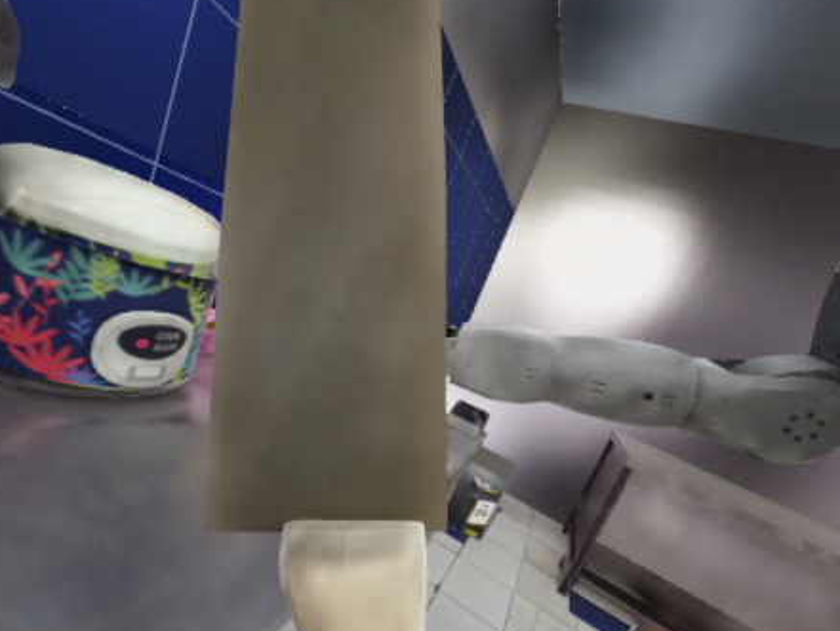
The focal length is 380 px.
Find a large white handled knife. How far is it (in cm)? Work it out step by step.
Position in the image: (366, 37)
Edges: (211, 367), (445, 367)
Span in pixels = 445 - 211 = 234 px
Real span ≈ 5.6 cm
Distance = focal length · real span / span in pixels = 380 · 5.6 / 234 = 9.1 cm
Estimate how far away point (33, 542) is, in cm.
27.5
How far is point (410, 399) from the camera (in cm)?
8.8
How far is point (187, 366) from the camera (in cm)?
57.4
